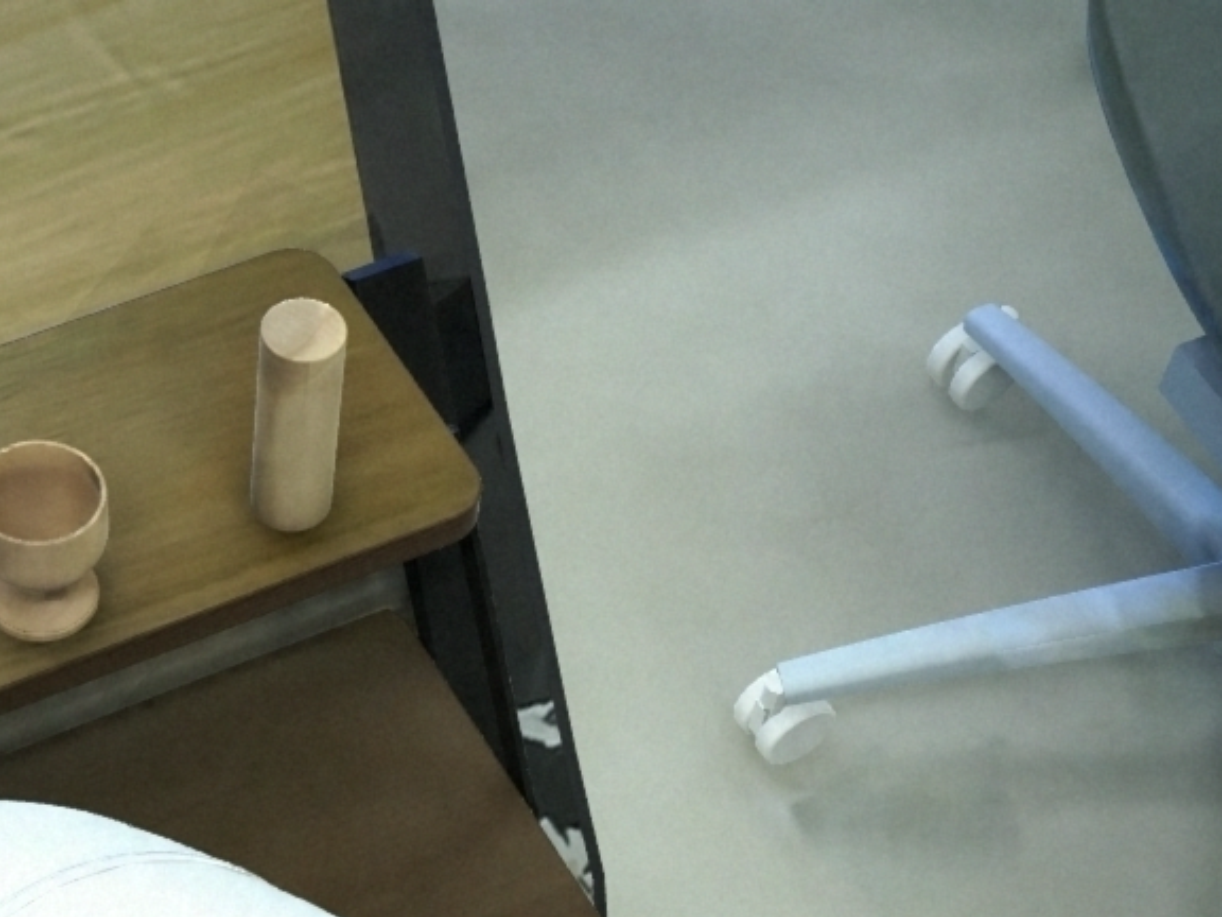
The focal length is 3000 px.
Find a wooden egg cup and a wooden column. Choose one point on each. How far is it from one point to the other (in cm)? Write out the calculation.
Wooden egg cup: at (64, 527), depth ≈ 104.2 cm
Wooden column: at (304, 370), depth ≈ 100.7 cm
Difference in the image plane ≈ 9.6 cm
Depth difference = 104.2 − 100.7 = 3.5 cm
Total distance = √(difference in the image plane² + depth difference²) = √(9.6² + 3.5²) = 10.2 cm
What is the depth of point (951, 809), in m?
2.03
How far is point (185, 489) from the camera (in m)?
1.09
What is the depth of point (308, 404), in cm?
102.1
